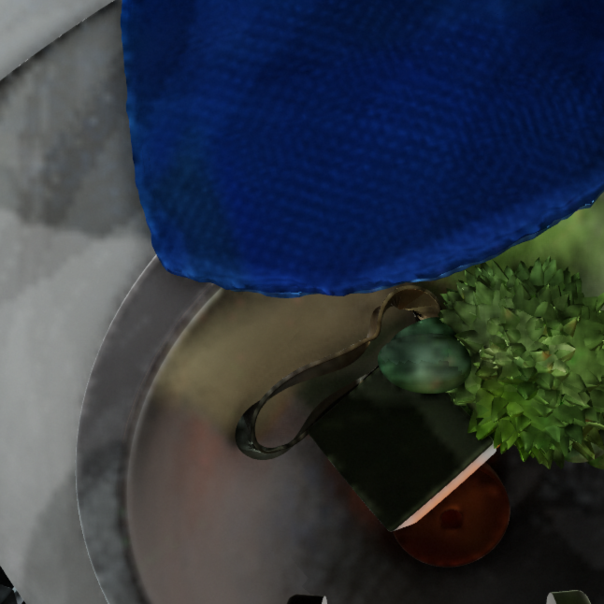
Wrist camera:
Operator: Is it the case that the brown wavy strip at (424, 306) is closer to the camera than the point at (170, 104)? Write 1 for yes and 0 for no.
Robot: 0
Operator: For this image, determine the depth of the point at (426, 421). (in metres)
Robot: Looking through the camera, the point at (426, 421) is about 0.110 metres away.
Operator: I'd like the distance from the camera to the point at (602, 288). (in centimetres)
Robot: The estimated depth of the point at (602, 288) from the camera is 11.1 centimetres.
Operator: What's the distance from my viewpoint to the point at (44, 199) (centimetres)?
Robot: The z-distance from the camera to the point at (44, 199) is 9.2 centimetres.
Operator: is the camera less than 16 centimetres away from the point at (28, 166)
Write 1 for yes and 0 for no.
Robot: 1
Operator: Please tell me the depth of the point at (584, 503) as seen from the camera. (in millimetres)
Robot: The z-distance from the camera to the point at (584, 503) is 135 millimetres.
